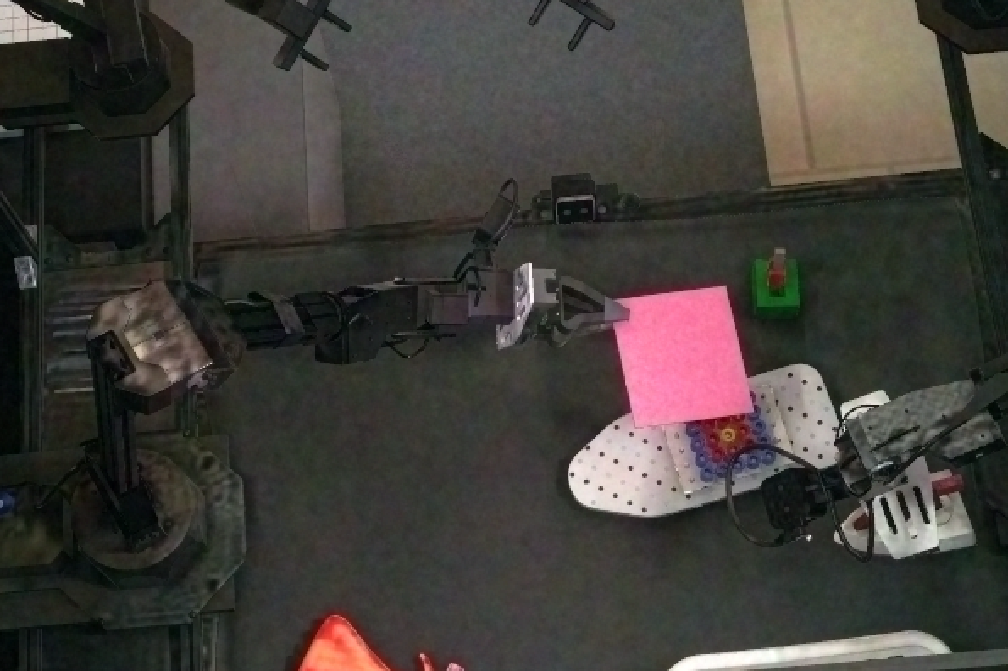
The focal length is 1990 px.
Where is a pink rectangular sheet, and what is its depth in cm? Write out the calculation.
Position in the image: (673, 387)
Edge pixels: (673, 293), (690, 421)
Size in the image = √((690 − 673)² + (421 − 293)²) = 129 px
True size ≈ 12.9 cm
Depth = focal length × true size ÷ size in the image = 1990 × 12.9 ÷ 129 = 199.0 cm
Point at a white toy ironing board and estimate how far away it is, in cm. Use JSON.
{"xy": [631, 458], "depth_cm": 202.0}
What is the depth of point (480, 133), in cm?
303.7
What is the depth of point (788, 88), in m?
3.021
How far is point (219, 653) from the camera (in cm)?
201.2
